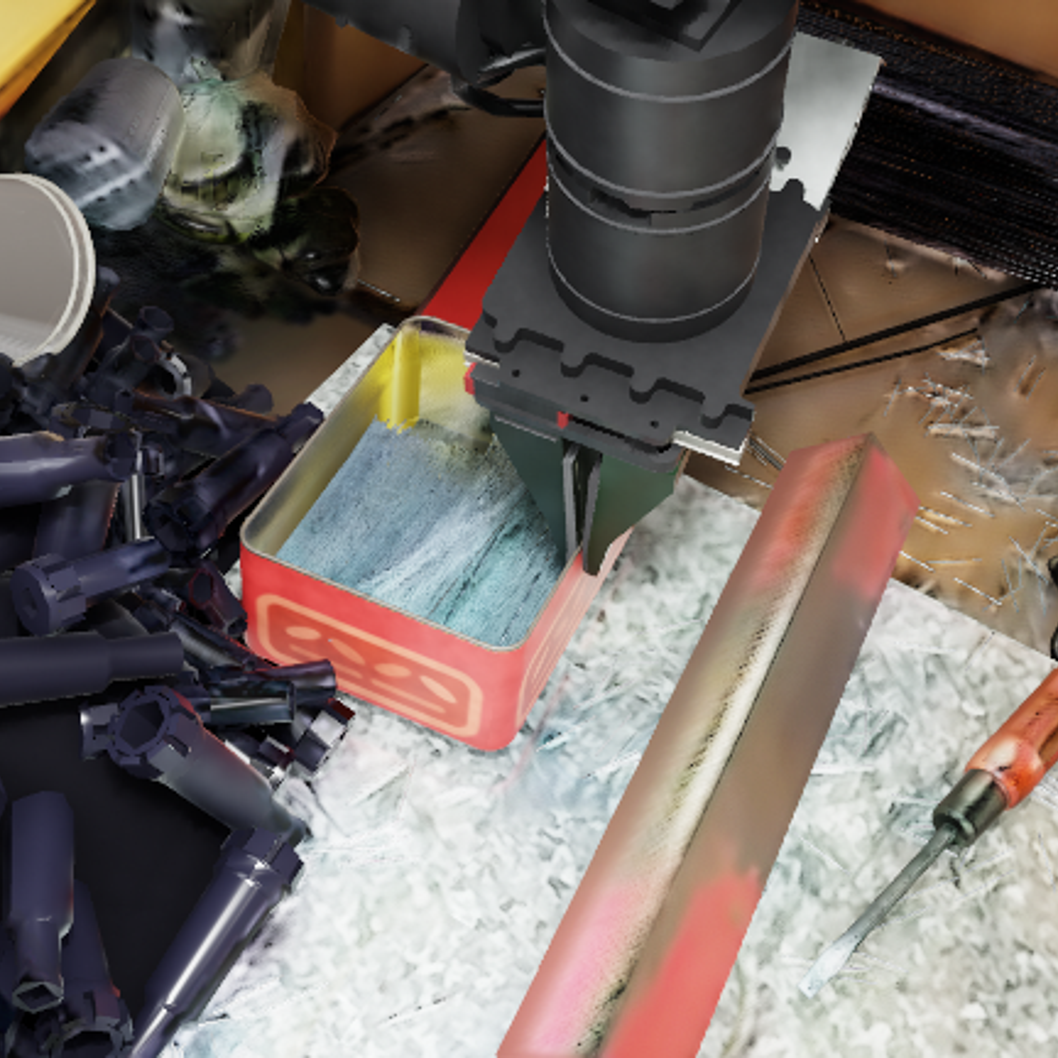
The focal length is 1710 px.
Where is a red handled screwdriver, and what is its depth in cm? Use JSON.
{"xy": [983, 787], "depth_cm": 52.8}
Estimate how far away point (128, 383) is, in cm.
56.7
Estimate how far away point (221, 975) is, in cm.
47.4
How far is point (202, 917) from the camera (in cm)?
47.6
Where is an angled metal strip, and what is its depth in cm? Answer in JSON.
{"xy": [721, 745], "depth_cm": 52.3}
